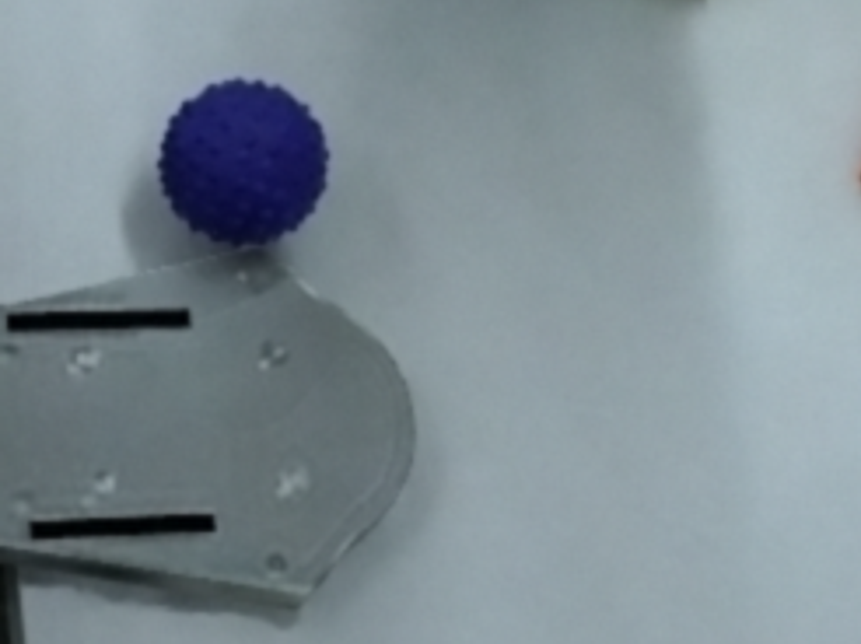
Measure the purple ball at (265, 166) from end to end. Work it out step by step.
Physical size ≈ 8.4 cm
Edges: (161, 149), (325, 177)
Apparent size = √((325 − 161)² + (177 − 149)²) = 166 px
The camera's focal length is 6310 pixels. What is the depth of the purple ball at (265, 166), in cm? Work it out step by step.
Depth = focal length × physical size / apparent size = 6310 × 8.4 / 166 = 319.3 cm
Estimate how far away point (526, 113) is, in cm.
336.6
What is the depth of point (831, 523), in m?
3.32
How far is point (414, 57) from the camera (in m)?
3.36
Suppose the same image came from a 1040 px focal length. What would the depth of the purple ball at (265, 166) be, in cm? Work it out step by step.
Depth = focal length × physical size / apparent size = 1040 × 8.4 / 166 = 52.6 cm
